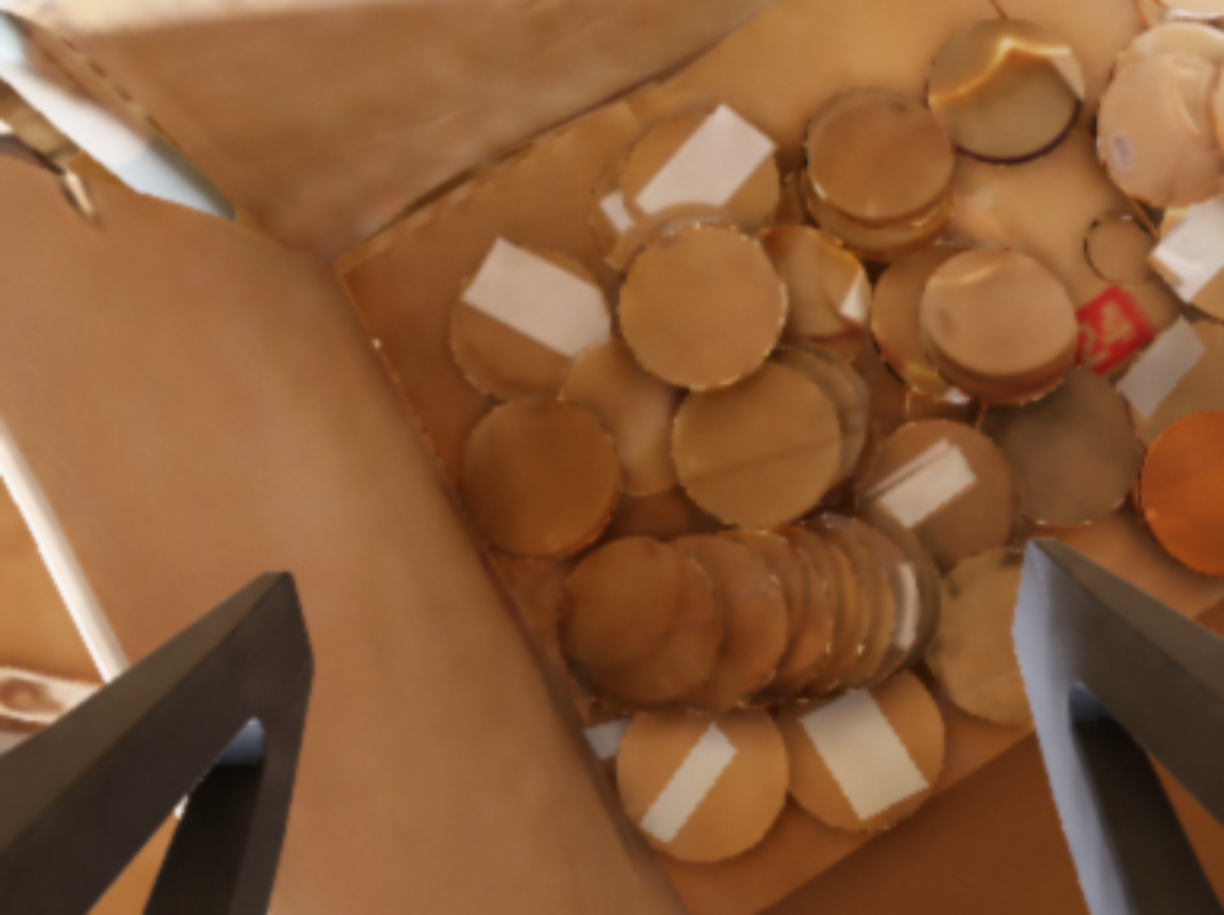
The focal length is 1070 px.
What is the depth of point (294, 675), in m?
0.110
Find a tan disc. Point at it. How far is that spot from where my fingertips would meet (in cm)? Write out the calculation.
Where the fingertips would meet: pixel (662, 599), depth ≈ 11.5 cm
Tan disc: pixel (780, 427), depth ≈ 31.8 cm
Forward = object depth - fingertip depth = 31.8 - 11.5 = 20.3 cm
Right of the fingertips ≈ 3.5 cm
Down from the fingertips ≈ 0.4 cm
Distance = √(forward² + right² + down²) = √(20.3² + 3.5² + 0.4²) = 20.6 cm
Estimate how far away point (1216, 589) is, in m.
0.327
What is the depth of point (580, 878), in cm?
24.2
